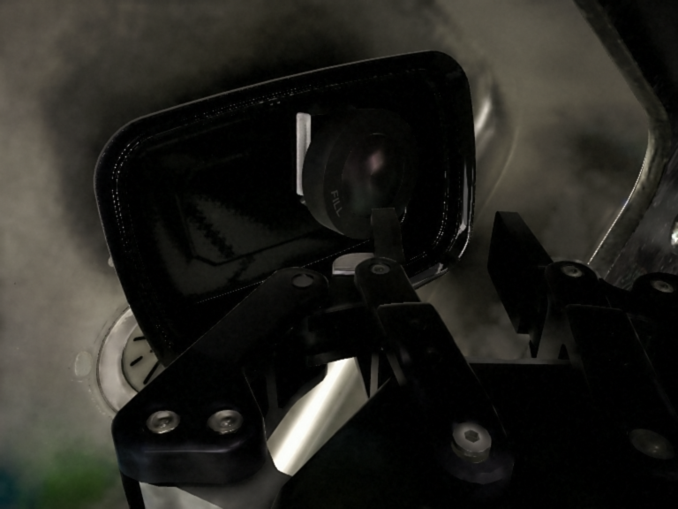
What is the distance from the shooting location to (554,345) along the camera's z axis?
0.368ft

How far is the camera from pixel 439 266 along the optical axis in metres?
0.373

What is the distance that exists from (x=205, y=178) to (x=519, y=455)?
10.39 inches

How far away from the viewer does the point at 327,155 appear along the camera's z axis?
30.1 centimetres

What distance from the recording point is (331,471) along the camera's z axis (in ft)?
0.258

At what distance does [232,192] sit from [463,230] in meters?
0.160

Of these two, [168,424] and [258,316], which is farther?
[258,316]

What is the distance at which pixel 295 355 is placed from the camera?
127mm

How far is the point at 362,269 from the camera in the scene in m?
0.127

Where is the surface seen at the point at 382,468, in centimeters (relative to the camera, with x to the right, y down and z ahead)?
(0.6, 3.2, 7.9)

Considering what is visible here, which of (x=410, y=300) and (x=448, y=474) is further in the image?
(x=410, y=300)

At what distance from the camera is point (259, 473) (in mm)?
86

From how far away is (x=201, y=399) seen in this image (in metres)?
0.088

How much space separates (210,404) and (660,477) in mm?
66

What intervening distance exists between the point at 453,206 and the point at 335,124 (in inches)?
4.19

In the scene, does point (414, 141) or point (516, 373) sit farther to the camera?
point (414, 141)

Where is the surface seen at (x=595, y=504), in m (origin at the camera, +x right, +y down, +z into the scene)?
(0.035, 0.034, 0.073)
